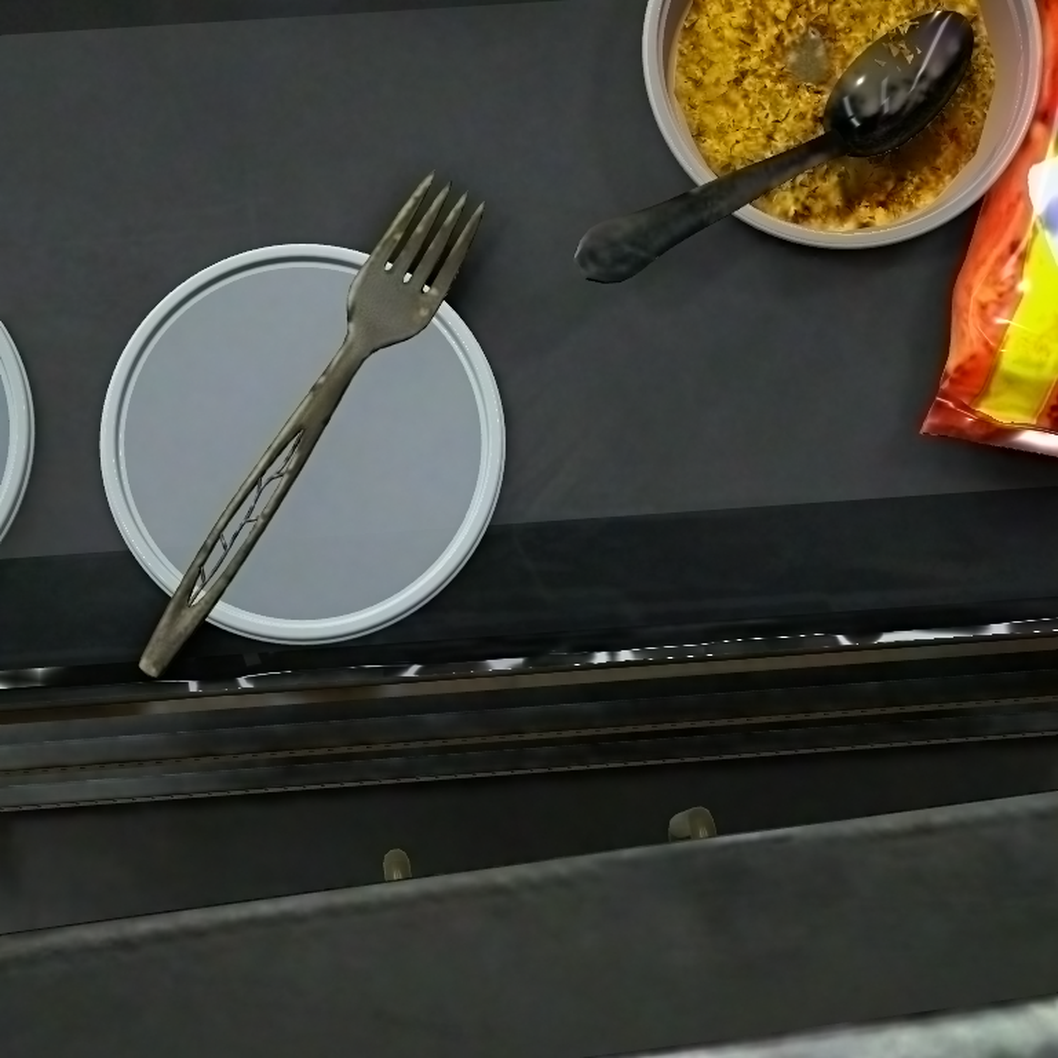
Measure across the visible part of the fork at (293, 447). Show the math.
Actual size ≈ 16.8 cm
Endpoints: (144, 672), (461, 195)
Apparent size = √((461 − 144)² + (672 − 195)²) = 573 px
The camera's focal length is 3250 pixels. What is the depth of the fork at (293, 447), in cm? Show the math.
Depth = focal length × actual size ÷ apparent size = 3250 × 16.8 ÷ 573 = 95.3 cm
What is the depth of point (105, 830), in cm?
176.5
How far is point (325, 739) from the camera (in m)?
1.273
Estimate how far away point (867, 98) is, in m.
0.974
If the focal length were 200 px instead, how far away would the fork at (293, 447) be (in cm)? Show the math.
Depth = focal length × actual size ÷ apparent size = 200 × 16.8 ÷ 573 = 5.9 cm
